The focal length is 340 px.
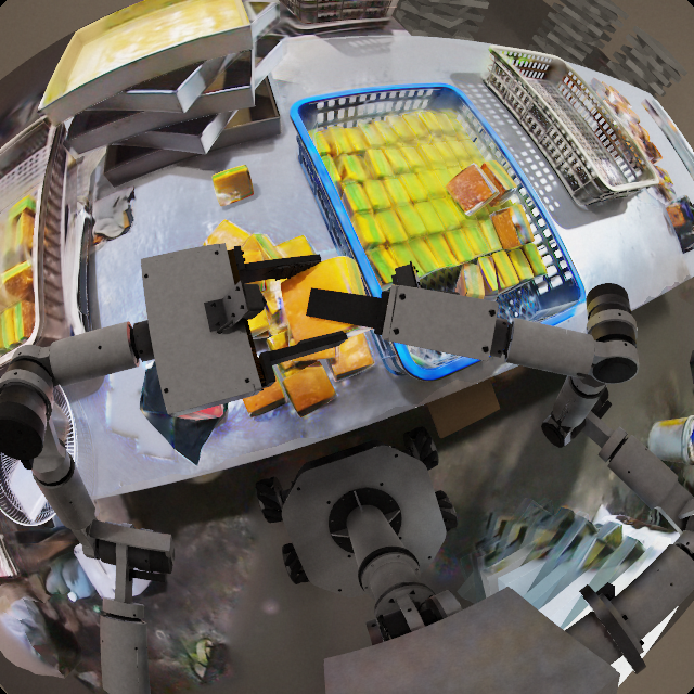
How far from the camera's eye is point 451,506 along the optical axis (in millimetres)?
1187

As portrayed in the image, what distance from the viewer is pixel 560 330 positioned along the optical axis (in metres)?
0.257

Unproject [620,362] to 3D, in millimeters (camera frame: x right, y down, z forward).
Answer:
(244, 14, 228)

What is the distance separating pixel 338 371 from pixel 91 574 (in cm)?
141.6

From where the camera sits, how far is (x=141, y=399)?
22.36 inches

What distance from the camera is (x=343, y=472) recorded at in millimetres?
1052

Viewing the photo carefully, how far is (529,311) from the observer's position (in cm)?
67.2

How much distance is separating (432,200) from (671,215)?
1194 millimetres

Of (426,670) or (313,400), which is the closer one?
(426,670)

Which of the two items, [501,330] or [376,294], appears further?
[376,294]

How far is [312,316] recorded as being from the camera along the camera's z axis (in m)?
0.327

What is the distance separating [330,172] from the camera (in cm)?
63.8

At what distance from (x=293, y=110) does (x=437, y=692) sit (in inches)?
37.17

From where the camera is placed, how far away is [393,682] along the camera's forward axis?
0.824 feet

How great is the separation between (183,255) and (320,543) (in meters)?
1.049

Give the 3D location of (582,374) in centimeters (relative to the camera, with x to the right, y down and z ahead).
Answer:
(21.4, 2.5, 25.1)

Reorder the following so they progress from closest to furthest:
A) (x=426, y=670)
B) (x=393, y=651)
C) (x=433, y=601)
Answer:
1. (x=426, y=670)
2. (x=393, y=651)
3. (x=433, y=601)

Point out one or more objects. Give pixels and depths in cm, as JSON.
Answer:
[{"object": "rectangular tray", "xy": [190, 34], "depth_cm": 45.6}, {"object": "cake block", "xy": [473, 198], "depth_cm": 56.8}, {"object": "blue plastic basket", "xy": [568, 305], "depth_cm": 56.3}, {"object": "grey crate", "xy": [592, 193], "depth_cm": 70.9}, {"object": "grey rag", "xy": [118, 206], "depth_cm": 61.1}]
